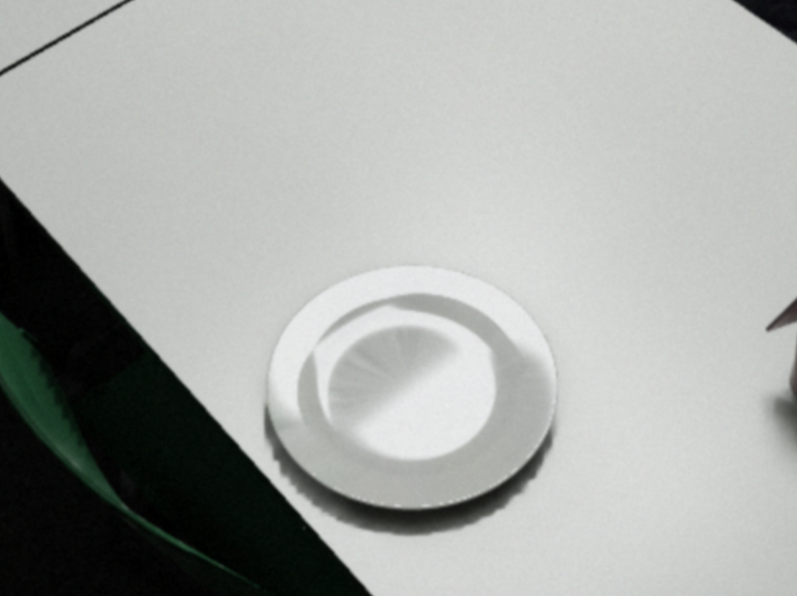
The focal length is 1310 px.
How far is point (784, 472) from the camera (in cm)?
113.4
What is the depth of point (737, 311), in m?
1.22
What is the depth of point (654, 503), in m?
1.13
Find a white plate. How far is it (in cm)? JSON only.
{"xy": [440, 412], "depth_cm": 118.2}
